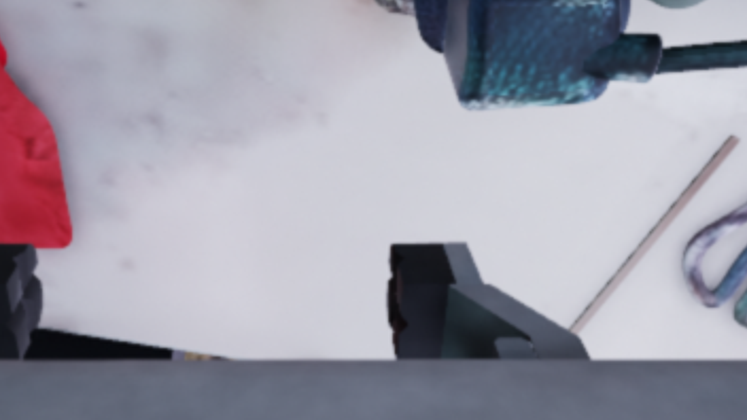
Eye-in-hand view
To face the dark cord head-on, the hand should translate 15.0 centimetres right and 0.3 centimetres up.
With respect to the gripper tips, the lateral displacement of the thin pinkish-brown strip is 24.7 centimetres right.
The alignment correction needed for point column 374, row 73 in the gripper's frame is 6.2 centimetres right and 4.9 centimetres down.
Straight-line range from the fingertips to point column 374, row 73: 27.9 centimetres.
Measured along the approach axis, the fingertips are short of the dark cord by 12.8 centimetres.
